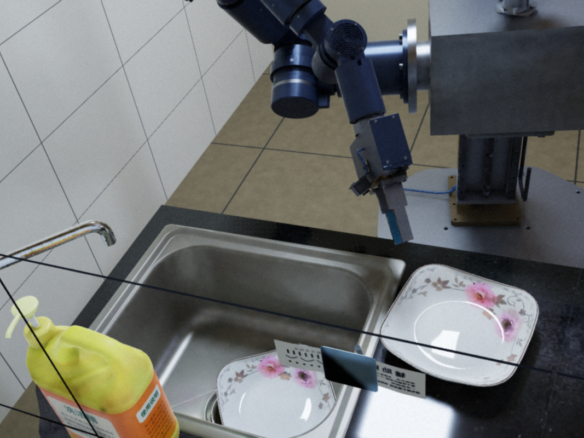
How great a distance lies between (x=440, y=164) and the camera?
8.145 feet

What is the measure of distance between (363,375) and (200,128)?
2327mm

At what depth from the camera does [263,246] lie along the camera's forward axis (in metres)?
1.093

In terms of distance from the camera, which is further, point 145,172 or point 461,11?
point 145,172

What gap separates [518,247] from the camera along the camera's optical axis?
1563 mm

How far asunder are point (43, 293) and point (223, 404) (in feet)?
3.641

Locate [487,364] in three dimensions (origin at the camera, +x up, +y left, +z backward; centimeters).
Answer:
(-18.9, -25.5, -85.1)

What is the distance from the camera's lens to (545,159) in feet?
7.958

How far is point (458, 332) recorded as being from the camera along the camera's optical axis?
2.920 feet

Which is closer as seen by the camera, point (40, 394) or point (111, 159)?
point (40, 394)

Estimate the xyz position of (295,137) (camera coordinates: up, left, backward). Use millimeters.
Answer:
(346, -14, -2750)

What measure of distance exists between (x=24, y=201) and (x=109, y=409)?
128.6cm

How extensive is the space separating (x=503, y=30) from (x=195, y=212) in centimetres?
61.4

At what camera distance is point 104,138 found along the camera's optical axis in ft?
6.934

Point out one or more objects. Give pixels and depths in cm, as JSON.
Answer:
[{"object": "wall hook", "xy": [341, 363], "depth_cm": 46.9}]

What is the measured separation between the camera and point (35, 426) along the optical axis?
71.83 inches

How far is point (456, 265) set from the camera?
0.999 meters

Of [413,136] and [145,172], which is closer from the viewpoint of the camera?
[145,172]
